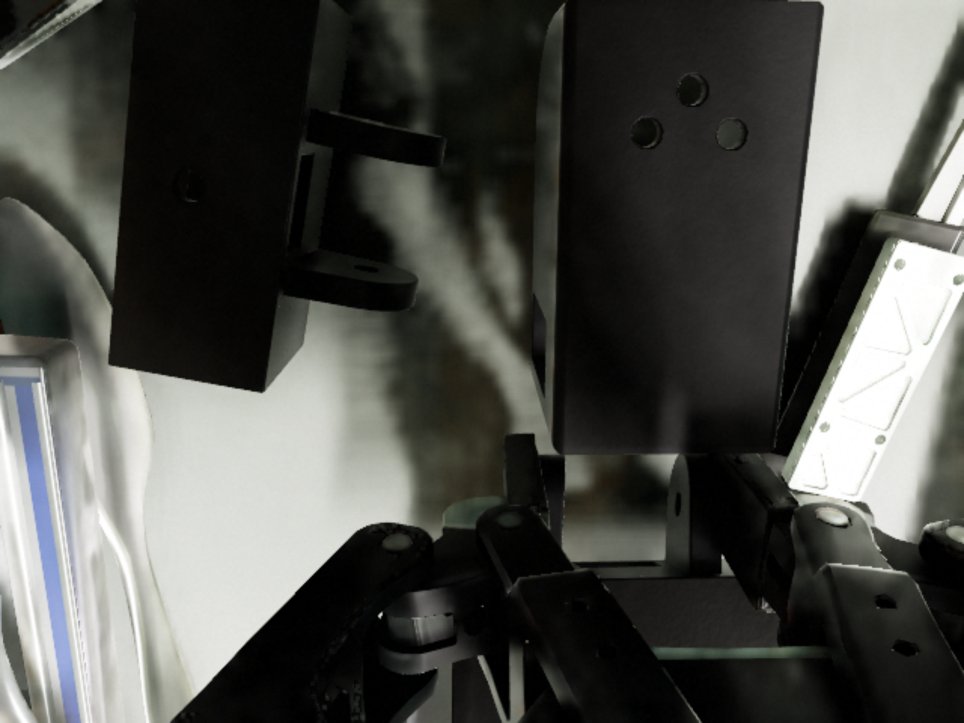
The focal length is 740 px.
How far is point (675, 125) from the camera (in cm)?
12.7
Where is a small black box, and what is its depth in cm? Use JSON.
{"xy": [677, 311], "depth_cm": 13.5}
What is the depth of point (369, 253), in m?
0.18
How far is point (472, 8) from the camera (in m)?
0.16
